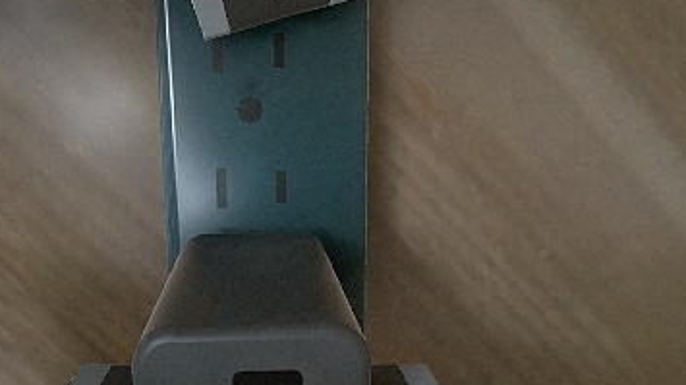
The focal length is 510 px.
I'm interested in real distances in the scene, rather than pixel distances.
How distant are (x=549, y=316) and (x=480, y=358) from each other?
0.024 m

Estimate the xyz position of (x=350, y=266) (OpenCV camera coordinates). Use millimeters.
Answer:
(1, 16, 114)

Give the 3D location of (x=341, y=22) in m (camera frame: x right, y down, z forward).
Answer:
(-0.001, -0.035, 0.104)

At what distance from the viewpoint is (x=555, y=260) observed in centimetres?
16.2

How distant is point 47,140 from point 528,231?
0.139m

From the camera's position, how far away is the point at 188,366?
60 millimetres

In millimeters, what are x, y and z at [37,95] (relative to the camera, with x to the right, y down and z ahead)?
(-83, -26, 126)

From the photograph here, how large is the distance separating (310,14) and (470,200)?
0.250 ft

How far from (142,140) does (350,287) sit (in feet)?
0.227

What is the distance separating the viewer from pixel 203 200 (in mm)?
106

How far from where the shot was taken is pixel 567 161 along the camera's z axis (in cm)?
15.7

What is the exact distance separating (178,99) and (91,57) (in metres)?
0.045

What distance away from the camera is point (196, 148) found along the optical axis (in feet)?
0.339

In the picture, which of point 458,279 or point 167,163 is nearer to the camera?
point 167,163

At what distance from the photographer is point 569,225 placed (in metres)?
0.160

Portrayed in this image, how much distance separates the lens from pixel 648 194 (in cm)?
16.3

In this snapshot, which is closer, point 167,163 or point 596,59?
point 167,163

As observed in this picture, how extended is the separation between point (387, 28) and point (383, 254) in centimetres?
6.3

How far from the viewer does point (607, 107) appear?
0.511ft

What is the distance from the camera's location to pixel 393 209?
0.492 ft
